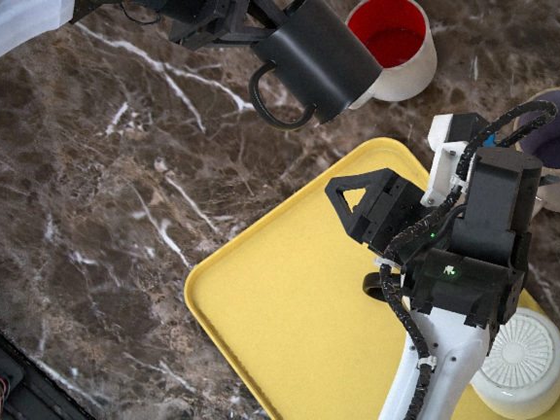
**Question:** Report the point-to-point distance between the spot at (19, 125) and the black mug at (320, 72). (Unit: cm)
**Answer:** 41

**Question:** Estimate the distance between the camera and the black mug at (320, 72). (Unit: cm)
**Answer:** 224

**Question:** What's the depth to the spot at (288, 237) (cm)?
**Answer:** 240

**Question:** What's the range from the camera to the spot at (385, 341) (cm)?
**Answer:** 235

